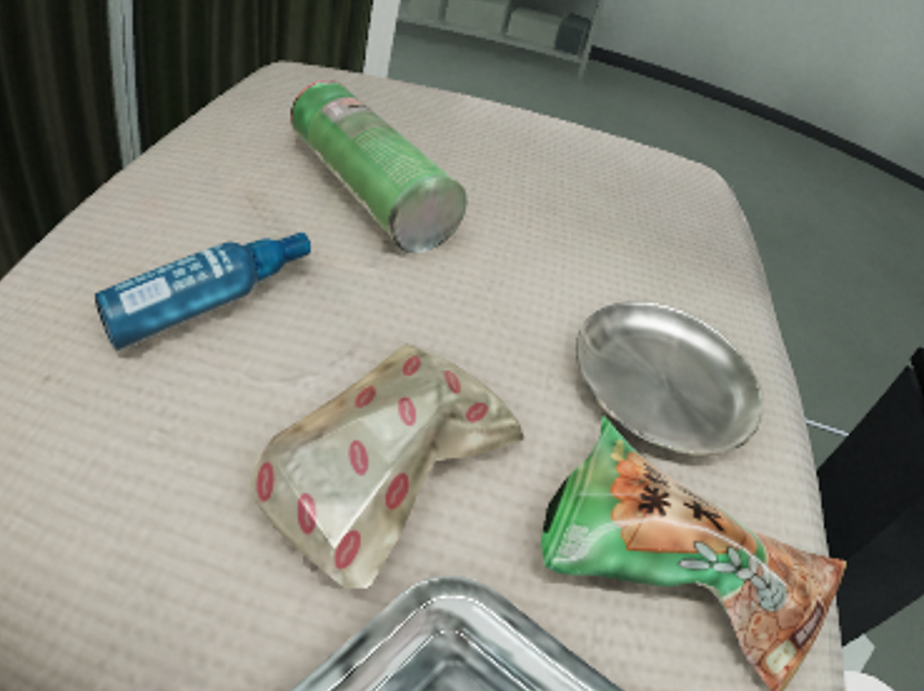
* **width across the silver plate:** 14.0 cm
